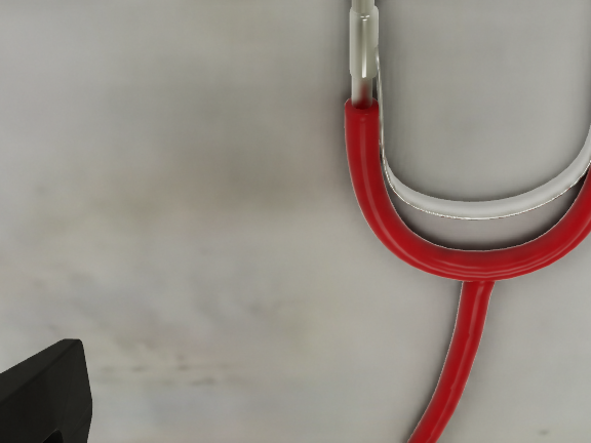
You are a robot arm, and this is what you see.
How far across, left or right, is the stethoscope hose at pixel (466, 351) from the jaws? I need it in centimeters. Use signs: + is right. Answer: 3.0
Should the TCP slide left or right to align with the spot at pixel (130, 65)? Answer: left
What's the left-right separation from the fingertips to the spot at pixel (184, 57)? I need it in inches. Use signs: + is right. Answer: -1.7
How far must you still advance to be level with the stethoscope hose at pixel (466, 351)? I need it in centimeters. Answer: 11.0
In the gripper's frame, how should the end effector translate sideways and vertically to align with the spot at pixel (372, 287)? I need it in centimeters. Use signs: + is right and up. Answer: 0.2, -5.9
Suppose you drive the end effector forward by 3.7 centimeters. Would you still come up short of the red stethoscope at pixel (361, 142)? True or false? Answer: True
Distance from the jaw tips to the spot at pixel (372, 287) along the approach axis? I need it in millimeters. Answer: 114
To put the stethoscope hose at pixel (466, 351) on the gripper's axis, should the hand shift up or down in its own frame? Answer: down
